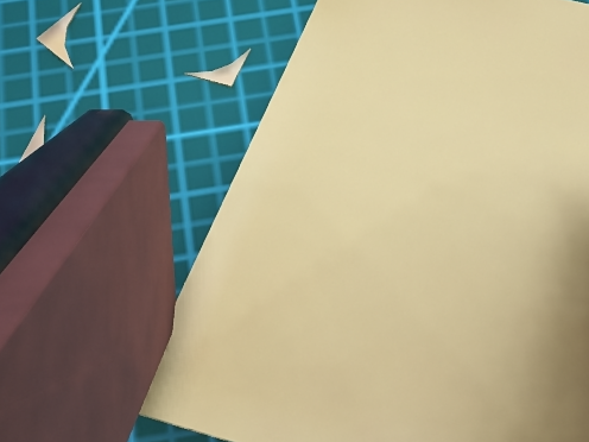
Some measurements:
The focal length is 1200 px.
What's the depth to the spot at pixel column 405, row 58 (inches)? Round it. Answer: 5 inches
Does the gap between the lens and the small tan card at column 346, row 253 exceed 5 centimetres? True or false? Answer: true
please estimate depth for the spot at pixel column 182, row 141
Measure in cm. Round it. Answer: 18 centimetres
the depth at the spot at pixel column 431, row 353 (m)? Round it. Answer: 0.11 metres
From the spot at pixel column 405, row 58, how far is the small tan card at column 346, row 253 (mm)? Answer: 23 millimetres
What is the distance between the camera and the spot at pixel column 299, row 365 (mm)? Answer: 107 millimetres
